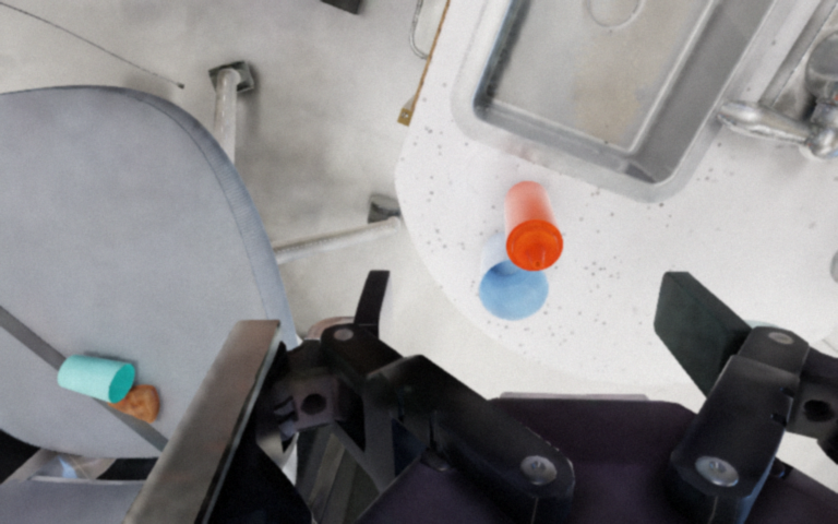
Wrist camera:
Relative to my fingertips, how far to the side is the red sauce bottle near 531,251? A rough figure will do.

My estimate is 3cm right.

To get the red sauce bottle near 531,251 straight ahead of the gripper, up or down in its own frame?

Go down.

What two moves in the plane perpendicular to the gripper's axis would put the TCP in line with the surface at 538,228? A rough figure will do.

Shift 3cm right and 3cm down.

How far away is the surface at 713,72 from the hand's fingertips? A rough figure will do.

Estimated at 29cm.

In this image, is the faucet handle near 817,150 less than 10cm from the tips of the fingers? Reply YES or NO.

NO.

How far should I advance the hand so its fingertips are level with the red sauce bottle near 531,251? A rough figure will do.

11cm in the pointing direction.

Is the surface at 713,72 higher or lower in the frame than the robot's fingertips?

In the frame, the surface at 713,72 appears higher than the robot's fingertips.

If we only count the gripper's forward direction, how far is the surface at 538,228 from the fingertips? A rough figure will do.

13cm more.

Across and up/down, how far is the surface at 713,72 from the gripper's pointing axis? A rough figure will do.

You'd move 17cm right and 5cm up.

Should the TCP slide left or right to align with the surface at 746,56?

Right, no doubt.

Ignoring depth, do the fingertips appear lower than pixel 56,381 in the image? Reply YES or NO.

NO.

